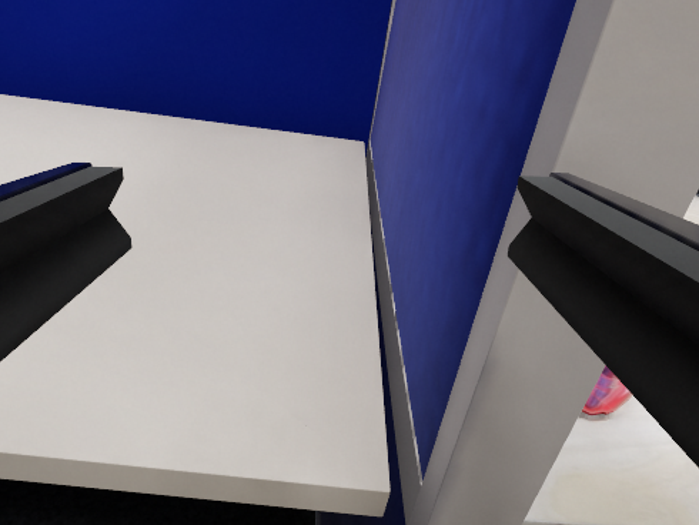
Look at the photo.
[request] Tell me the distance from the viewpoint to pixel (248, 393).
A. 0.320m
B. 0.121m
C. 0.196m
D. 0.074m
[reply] A
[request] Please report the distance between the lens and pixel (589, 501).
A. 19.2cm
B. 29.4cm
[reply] B
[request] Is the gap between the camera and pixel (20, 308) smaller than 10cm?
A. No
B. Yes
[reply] B
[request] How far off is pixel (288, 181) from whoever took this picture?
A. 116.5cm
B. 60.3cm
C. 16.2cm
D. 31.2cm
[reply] B
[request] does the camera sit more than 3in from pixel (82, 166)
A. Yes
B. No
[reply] A
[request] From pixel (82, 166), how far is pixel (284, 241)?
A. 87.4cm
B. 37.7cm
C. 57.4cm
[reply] B
